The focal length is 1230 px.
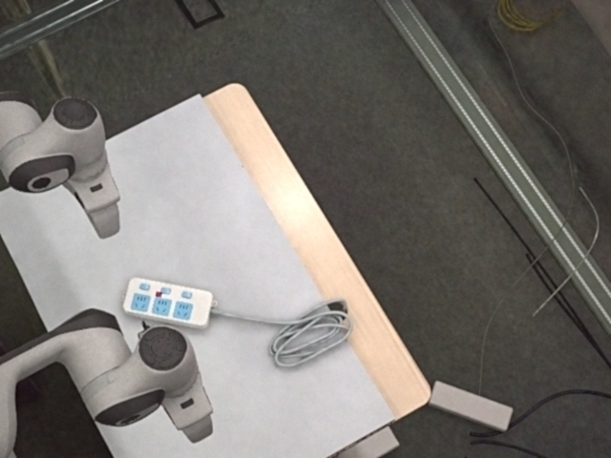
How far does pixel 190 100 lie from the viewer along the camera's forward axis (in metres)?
2.591

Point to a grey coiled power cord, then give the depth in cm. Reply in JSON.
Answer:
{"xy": [275, 341], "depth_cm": 239.5}

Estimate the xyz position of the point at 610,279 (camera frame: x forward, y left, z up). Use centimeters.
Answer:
(314.5, -78.2, -12.8)

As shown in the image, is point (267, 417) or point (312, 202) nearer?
point (267, 417)

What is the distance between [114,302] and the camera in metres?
2.433

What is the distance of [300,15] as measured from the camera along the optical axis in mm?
3398

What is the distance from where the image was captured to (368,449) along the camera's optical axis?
2.949 m

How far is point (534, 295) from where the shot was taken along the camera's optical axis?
312.6 cm

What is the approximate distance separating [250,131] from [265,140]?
0.128 ft

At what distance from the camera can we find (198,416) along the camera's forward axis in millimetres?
1900

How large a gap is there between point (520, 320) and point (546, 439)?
306 mm

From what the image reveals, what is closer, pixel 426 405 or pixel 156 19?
pixel 426 405

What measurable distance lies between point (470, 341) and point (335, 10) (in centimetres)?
100.1

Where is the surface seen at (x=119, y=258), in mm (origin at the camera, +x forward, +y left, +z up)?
(2466, 373, -59)

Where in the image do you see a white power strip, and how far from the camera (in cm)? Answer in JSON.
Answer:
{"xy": [196, 314], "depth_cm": 239.7}

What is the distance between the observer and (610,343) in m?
3.084

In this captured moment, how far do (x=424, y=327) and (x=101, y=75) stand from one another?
110.4 centimetres

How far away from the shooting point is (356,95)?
10.874 feet

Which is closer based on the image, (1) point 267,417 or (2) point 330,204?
(1) point 267,417
